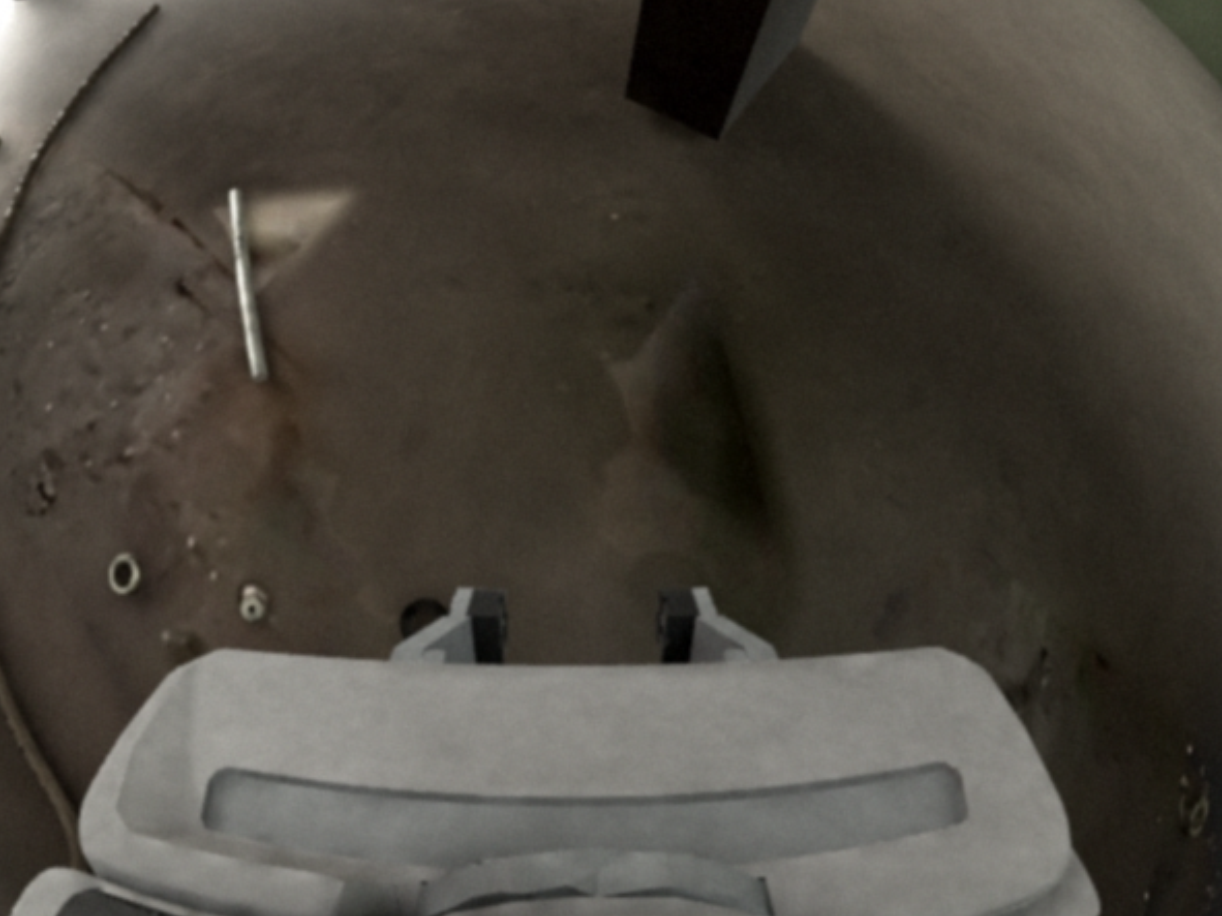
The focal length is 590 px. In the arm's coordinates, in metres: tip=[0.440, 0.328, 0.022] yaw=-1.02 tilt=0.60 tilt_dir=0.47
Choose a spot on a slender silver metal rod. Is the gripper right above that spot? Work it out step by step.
Slender silver metal rod: pixel (247, 315)
Where the gripper would land: (568, 608)
Offset right in the image ≈ -0.176 m
Offset up in the image ≈ 0.151 m
Image right, in the arm's axes = (cos(yaw), sin(yaw)) = (cos(-1.02), sin(-1.02)) = (0.523, -0.852)
Image up, in the arm's axes = (-sin(yaw), cos(yaw)) = (0.852, 0.523)
Move = offset right × image right + offset up × image up = -0.176 × (0.523, -0.852) + 0.151 × (0.852, 0.523) = (0.037, 0.229) m
New position = tip + move = (0.440, 0.328) + (0.037, 0.229) = (0.477, 0.557) m
Length of the move = √(0.037² + 0.229²) = 0.232 m
Lined up (within 0.02 m)? 0.232 ≥ 0.02, so no
